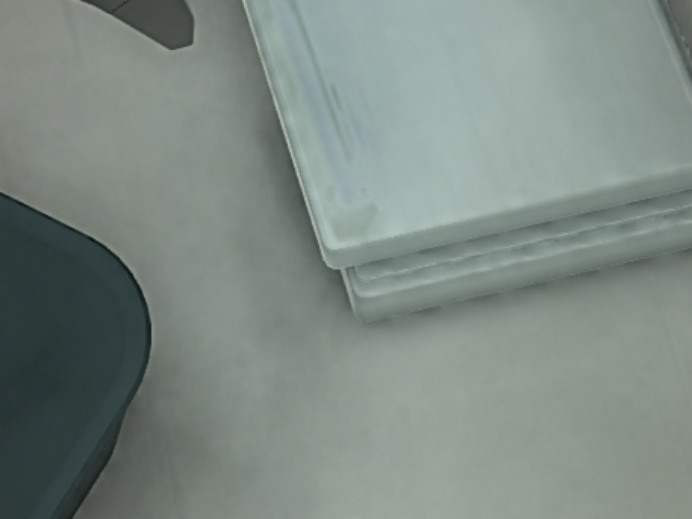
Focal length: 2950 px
Depth reading at point (506,20) (m)? about 0.451m
For the log: distance between point (489,179) and point (376,61) (m)? about 0.027m
depth from camera for point (312,344)
I need it in m. about 0.450m
What's the distance from my viewpoint to point (477,90) (m)? about 0.446m
Can you measure point (477,90) to point (638,76) (m)? about 0.024m
Could you work out the distance between point (312,344) and point (161,232) (m)? about 0.031m
